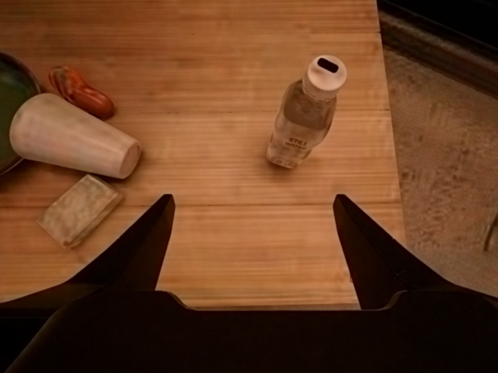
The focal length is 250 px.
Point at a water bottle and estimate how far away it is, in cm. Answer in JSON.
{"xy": [300, 115], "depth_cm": 22.6}
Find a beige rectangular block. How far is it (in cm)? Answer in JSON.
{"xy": [80, 213], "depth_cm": 35.2}
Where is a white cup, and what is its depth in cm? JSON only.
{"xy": [113, 152], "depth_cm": 32.9}
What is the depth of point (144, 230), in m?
0.105
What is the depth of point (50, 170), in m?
0.390
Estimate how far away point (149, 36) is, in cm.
43.7
